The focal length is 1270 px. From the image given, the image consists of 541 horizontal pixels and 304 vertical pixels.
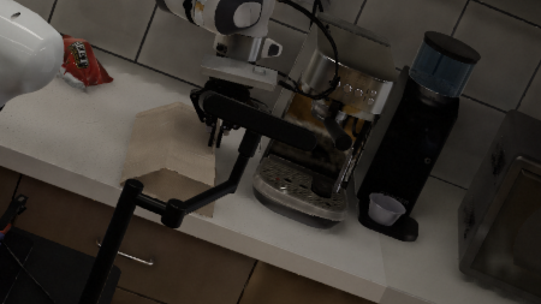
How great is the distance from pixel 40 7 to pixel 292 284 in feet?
2.86

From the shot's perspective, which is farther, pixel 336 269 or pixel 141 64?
pixel 141 64

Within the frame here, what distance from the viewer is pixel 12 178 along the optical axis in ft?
7.24

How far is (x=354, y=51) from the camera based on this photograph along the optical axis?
2.36 meters

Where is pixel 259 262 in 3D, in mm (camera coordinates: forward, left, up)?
(2262, 20, -196)

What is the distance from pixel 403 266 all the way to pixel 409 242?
4.70 inches

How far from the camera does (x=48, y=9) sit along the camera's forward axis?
2708mm

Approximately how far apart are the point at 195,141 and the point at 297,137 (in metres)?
0.58

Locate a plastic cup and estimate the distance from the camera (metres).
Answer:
[379, 203], 2.485 metres

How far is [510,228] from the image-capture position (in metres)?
2.34

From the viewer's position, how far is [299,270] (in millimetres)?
2234

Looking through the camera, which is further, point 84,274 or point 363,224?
point 363,224

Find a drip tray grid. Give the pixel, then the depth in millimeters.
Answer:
(272, 168), 2398 millimeters

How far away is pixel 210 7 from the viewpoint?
6.950ft

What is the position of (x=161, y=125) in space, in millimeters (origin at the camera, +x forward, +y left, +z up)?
(2384, 204, 50)

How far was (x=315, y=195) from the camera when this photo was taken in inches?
93.08

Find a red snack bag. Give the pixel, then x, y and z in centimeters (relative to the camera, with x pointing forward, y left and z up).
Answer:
(78, 66), at (247.5, 37.3, 16.6)

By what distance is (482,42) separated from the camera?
2.73 metres

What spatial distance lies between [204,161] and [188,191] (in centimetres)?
6.2

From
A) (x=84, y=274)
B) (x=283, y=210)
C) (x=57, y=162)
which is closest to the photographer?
(x=84, y=274)
